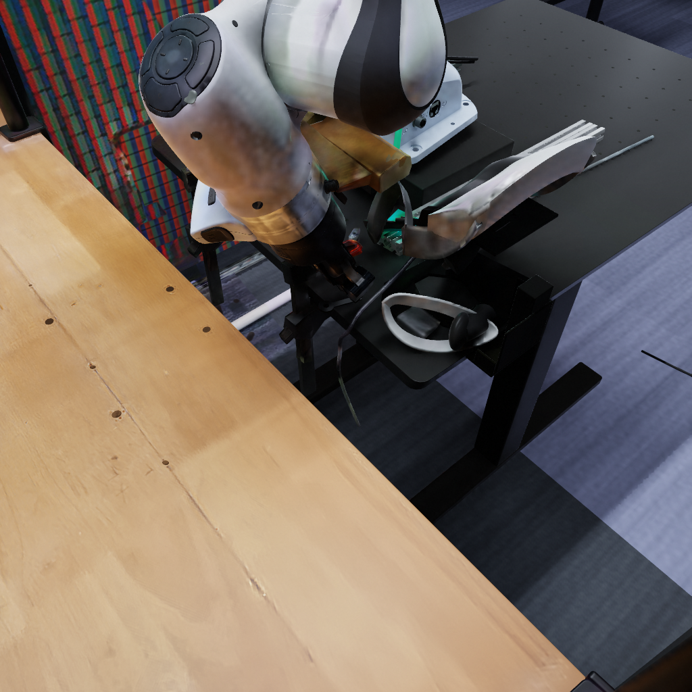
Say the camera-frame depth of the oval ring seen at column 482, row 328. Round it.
68 centimeters
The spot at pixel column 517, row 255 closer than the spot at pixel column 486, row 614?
No
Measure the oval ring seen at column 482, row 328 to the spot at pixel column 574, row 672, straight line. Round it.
33 centimeters
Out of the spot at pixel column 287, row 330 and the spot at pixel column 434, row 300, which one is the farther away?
The spot at pixel column 287, row 330
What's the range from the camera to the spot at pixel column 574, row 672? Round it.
47 centimeters
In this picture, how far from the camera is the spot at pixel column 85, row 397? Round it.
63 centimeters
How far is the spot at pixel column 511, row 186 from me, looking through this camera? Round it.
57 centimeters
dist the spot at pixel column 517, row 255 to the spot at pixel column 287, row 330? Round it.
30 centimeters
